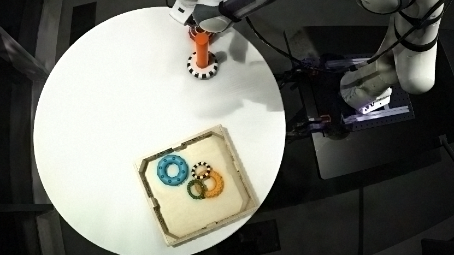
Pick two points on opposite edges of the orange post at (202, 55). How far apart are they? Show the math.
True size ≈ 8.6 cm
Edges: (190, 55), (215, 55)
Size in pixels = 215 - 190 = 25 px
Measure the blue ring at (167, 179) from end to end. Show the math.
True size ≈ 9.6 cm
Edges: (161, 181), (183, 159)
Size in pixels = √((183 - 161)² + (181 - 159)²) = 31 px
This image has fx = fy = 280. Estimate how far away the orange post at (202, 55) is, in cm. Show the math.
Distance = focal length × true size / size in pixels = 280 × 8.6 / 25 = 96.3 cm
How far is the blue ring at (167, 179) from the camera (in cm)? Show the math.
Distance = focal length × true size / size in pixels = 280 × 9.6 / 31 = 86.7 cm
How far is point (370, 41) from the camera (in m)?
1.077
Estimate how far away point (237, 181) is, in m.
0.869
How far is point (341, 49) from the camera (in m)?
1.049
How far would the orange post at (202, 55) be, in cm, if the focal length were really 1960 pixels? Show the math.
Distance = focal length × true size / size in pixels = 1960 × 8.6 / 25 = 674.2 cm
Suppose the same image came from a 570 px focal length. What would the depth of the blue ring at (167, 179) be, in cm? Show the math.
Distance = focal length × true size / size in pixels = 570 × 9.6 / 31 = 176.5 cm
